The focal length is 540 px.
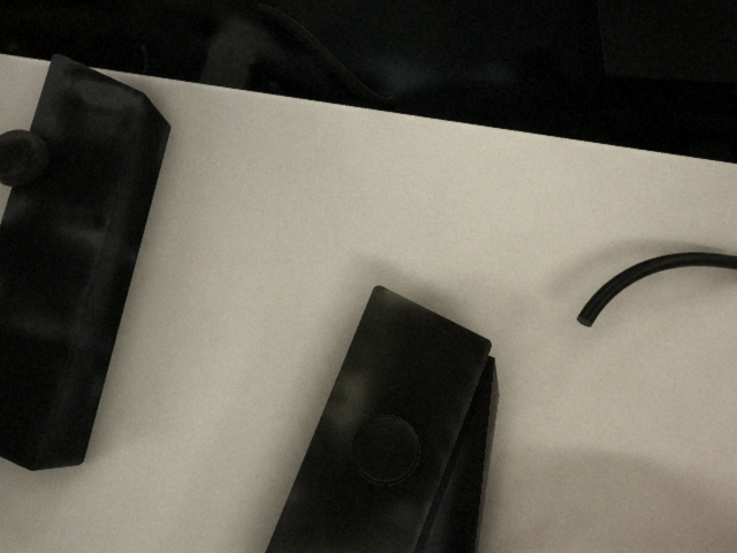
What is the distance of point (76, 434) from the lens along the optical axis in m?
0.173

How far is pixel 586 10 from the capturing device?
3.229ft

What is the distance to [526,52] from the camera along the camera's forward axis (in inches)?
46.60

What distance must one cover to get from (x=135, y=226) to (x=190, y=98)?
0.061m

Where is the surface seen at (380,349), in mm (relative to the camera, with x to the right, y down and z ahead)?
(4, 22, 161)

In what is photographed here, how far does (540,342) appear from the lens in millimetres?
188

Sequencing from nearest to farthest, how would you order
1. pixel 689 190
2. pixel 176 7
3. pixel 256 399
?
1. pixel 256 399
2. pixel 689 190
3. pixel 176 7

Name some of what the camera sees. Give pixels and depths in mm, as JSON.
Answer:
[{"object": "black elongated block", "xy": [23, 361], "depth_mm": 166}]

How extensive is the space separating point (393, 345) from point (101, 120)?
12.9 centimetres

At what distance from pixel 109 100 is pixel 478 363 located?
15.6 centimetres

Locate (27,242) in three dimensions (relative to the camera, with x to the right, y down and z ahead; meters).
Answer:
(-0.108, -0.011, 0.179)

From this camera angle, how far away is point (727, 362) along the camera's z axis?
18.4cm

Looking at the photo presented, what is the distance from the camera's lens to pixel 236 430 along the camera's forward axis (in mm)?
181

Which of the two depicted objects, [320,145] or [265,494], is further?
[320,145]

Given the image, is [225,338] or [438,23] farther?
[438,23]

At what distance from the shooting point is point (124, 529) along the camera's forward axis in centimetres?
17.2

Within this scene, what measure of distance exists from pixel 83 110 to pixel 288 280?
0.092 metres

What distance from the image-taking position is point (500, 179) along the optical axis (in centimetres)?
21.0
